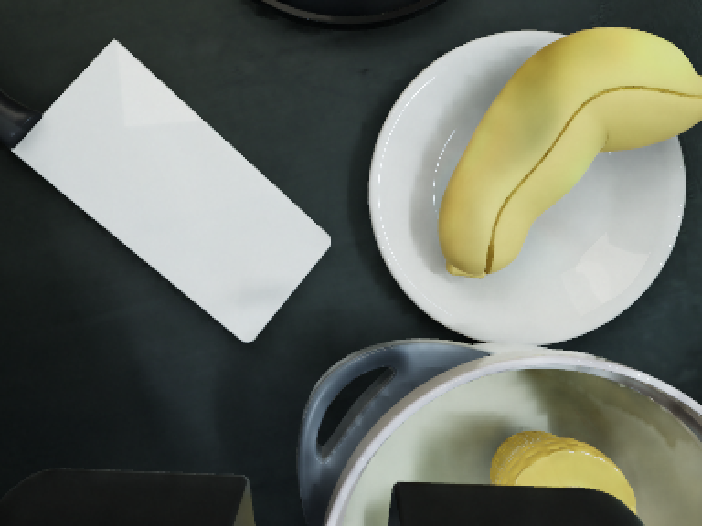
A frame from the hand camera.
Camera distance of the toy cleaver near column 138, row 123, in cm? 18.8 cm
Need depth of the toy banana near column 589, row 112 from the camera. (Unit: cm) 15.3 cm
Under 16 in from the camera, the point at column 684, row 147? Yep
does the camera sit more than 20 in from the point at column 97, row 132 Nope
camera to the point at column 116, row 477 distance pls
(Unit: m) 0.046 m
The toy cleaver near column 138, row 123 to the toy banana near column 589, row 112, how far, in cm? 14.1 cm
